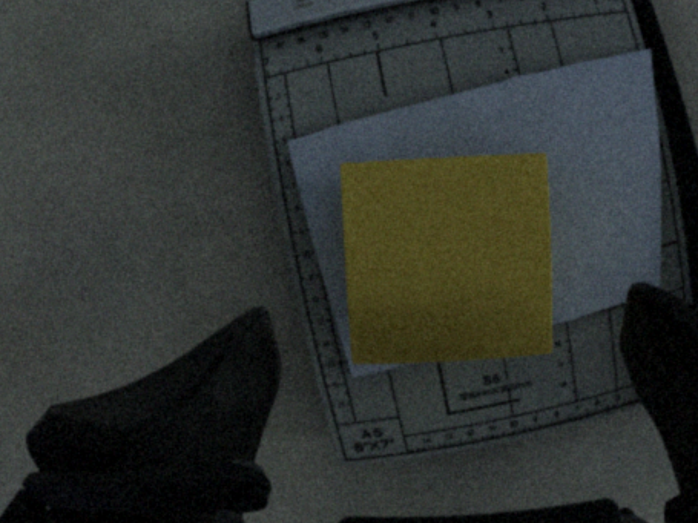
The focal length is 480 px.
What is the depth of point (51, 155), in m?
0.244
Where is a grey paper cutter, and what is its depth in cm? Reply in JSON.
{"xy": [537, 6], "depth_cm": 19.7}
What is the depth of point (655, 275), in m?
0.191
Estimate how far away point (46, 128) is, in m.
0.245
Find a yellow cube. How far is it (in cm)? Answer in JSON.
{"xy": [490, 295], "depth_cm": 13.5}
